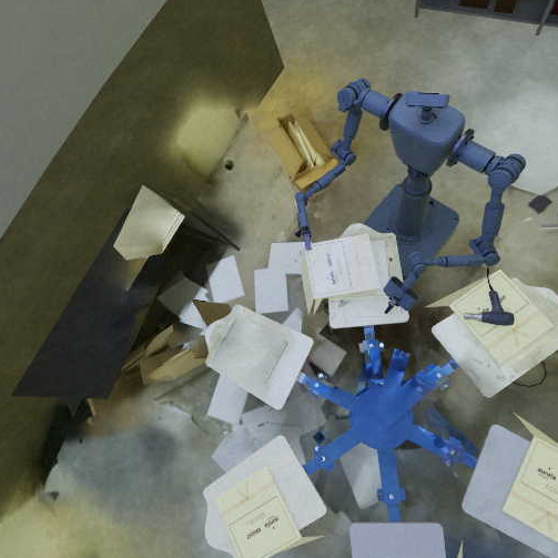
What's the distance to the hot air blower at [497, 320] from the camera position? Tell me briefly.
The hot air blower at [497, 320] lies at roughly 1.84 m from the camera.
The blank white paper sheet at [270, 290] vs the gift box at [345, 260]: is the first one nearer the camera?
No
Need to know if point [401, 295] is further from the camera than point [166, 290].
No
Could you estimate how much farther point [280, 296] is from the camera than point [519, 314]? Tell me briefly.
Point [280, 296] sits deeper in the scene than point [519, 314], by 1.27 m.
How much distance separates the camera from the beige printed box at [527, 320]? Tell me briefly.
The z-distance from the camera to the beige printed box at [527, 320] is 1.86 m.
